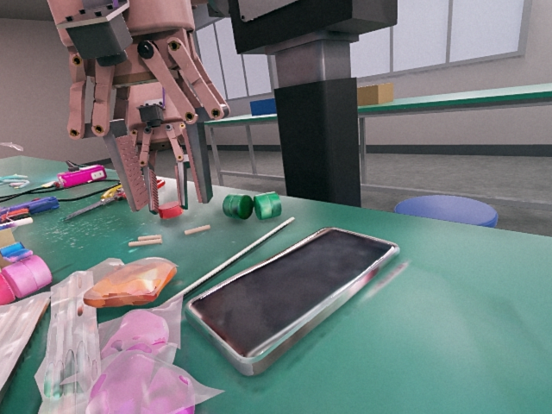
(1) Which is farther from the spot the photo was taken from, the long white stick at pixel x=199, y=281 or the pink power strip at pixel x=65, y=182?
Solution: The pink power strip
(2) Which one is closer to the lens, the orange packet at pixel x=129, y=282 or the black phone at pixel x=238, y=316, in this image?
Solution: The black phone
(3) Need to know the nearer one: the green bottle cap at pixel x=234, y=208 or pixel x=330, y=346.
Solution: Pixel x=330, y=346
(4) Checking: how far is pixel x=398, y=406 from my camera right now, in metres?
Solution: 0.137 metres
(5) What depth would a depth sensor at the camera report for pixel x=38, y=241, in metres?
Solution: 0.402 metres
(6) Report the depth value at pixel x=308, y=44. [metres]
Solution: 0.576 metres
(7) Give me the range from the camera to pixel x=549, y=274. [metres]
Solution: 0.208 metres
